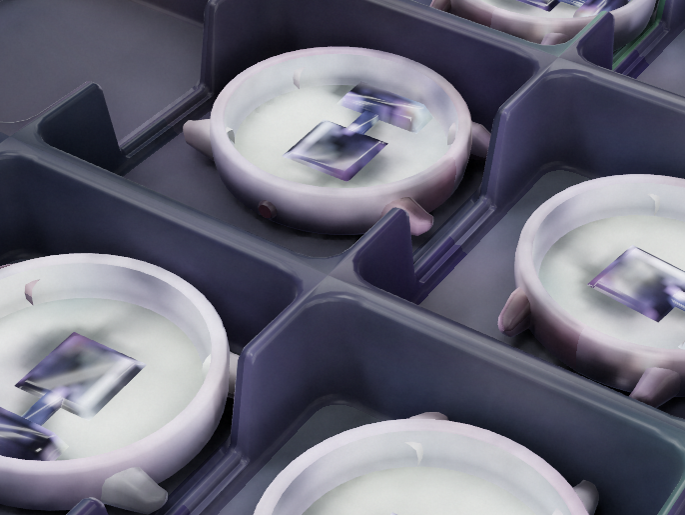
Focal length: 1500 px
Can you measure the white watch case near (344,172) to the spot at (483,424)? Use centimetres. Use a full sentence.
The segment joining the white watch case near (344,172) and the spot at (483,424) has a length of 6.4 centimetres.
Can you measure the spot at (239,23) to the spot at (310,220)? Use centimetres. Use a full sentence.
The segment joining the spot at (239,23) and the spot at (310,220) has a length of 5.1 centimetres.
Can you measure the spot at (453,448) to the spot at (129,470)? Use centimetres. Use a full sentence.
The segment joining the spot at (453,448) and the spot at (129,470) has a length of 4.4 centimetres.
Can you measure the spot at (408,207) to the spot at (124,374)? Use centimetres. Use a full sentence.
The segment joining the spot at (408,207) and the spot at (124,374) has a length of 5.6 centimetres.
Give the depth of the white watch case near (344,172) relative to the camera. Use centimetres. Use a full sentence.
The estimated depth of the white watch case near (344,172) from the camera is 25.6 centimetres.
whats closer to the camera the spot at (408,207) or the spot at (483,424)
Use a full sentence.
Of the spot at (408,207) and the spot at (483,424), nearest the camera position is the spot at (483,424).
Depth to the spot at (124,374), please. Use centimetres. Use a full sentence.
The distance between the lens and the spot at (124,374) is 21.8 centimetres.
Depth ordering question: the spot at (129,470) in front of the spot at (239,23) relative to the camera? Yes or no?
yes
